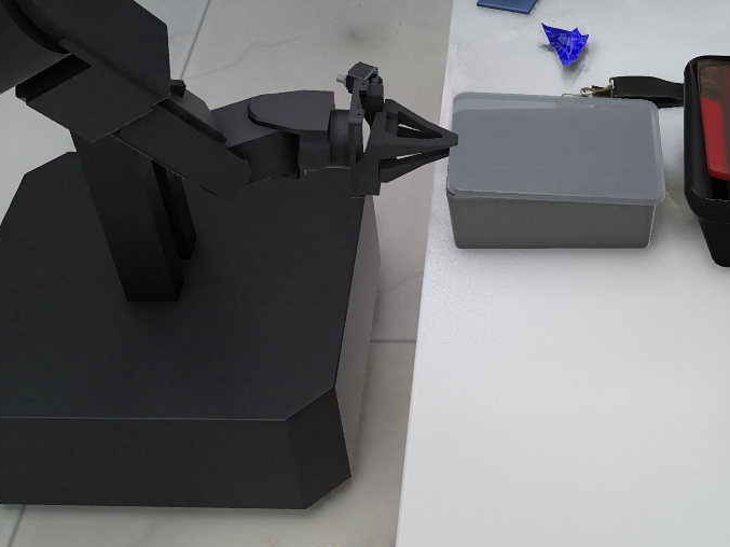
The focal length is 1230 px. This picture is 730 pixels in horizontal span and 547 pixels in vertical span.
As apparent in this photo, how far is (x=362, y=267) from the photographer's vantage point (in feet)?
6.534

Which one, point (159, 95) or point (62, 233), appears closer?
point (159, 95)

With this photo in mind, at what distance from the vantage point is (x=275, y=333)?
5.951 ft

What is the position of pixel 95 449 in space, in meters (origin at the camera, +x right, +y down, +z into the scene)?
(-0.387, 0.253, 1.781)

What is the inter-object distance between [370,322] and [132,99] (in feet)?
3.582

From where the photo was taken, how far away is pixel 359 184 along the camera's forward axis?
1190 millimetres

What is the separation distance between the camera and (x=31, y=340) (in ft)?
6.089

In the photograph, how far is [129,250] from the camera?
1819mm

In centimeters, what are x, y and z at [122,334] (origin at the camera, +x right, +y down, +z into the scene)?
(-36.1, 9.1, 184.6)

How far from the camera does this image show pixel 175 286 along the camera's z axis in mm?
1871

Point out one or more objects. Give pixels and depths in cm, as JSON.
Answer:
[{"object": "grey lidded box", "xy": [521, 140], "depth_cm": 117.7}, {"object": "blue rectangular slab", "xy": [501, 3], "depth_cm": 151.3}, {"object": "blue crumpled scrap", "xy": [568, 40], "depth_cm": 144.3}]

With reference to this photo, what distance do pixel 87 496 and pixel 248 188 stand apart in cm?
56.4

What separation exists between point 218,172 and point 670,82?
53.7cm

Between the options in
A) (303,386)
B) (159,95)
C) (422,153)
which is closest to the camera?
(159,95)

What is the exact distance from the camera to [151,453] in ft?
5.824

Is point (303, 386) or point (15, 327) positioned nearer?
point (303, 386)

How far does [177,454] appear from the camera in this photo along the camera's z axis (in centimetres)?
177.1

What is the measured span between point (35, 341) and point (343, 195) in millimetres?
540
